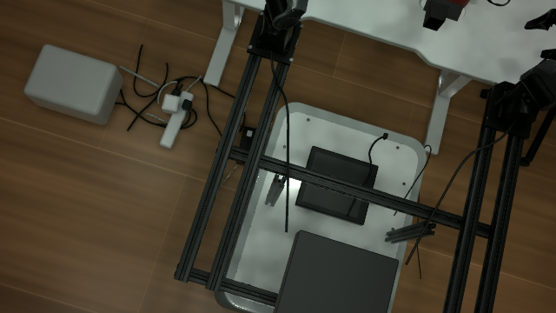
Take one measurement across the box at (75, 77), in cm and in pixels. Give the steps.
Actual span ≈ 24.5 cm
Opposite edges: (64, 113), (83, 54)
Span in the image = √((83 − 64)² + (113 − 54)²) = 62 px
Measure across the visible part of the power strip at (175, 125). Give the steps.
Actual span ≈ 24.7 cm
Opposite edges: (170, 148), (183, 91)
Span in the image = √((183 − 170)² + (148 − 91)²) = 58 px
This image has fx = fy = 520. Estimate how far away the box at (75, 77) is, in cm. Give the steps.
Depth = focal length × actual span ÷ span in the image = 520 × 24.5 ÷ 62 = 205.5 cm
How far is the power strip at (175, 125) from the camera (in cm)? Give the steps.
Depth = focal length × actual span ÷ span in the image = 520 × 24.7 ÷ 58 = 221.4 cm
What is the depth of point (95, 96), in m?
1.979
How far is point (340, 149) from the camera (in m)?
1.658
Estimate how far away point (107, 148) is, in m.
2.099
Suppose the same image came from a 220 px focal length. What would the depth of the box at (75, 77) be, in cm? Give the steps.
Depth = focal length × actual span ÷ span in the image = 220 × 24.5 ÷ 62 = 86.9 cm
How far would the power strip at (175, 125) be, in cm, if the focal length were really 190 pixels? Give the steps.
Depth = focal length × actual span ÷ span in the image = 190 × 24.7 ÷ 58 = 80.9 cm
